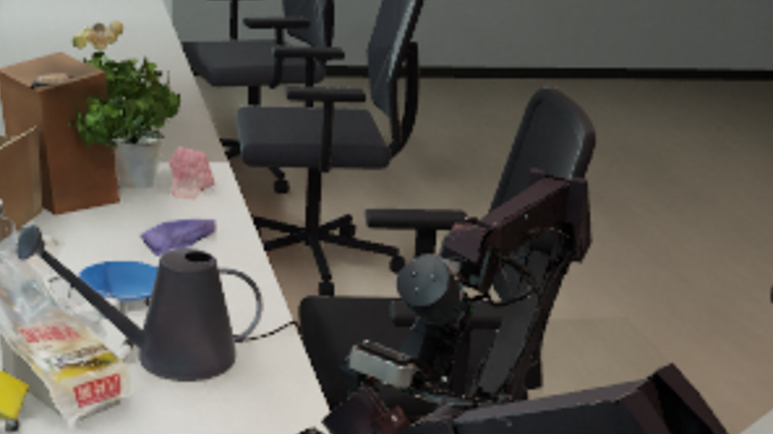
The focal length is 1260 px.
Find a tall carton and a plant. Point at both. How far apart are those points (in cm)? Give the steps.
Tall carton: pixel (22, 87), depth ≈ 242.6 cm
Plant: pixel (121, 124), depth ≈ 243.7 cm
Offset in the image plane ≈ 20.1 cm
Depth offset = 243.7 − 242.6 = 1.1 cm
Distance = √(offset in the image plane² + depth offset²) = √(20.1² + 1.1²) = 20.1 cm
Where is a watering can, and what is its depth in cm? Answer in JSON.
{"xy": [184, 351], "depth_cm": 187.8}
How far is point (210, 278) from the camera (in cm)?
186.8
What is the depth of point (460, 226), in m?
1.440
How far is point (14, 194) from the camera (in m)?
2.374
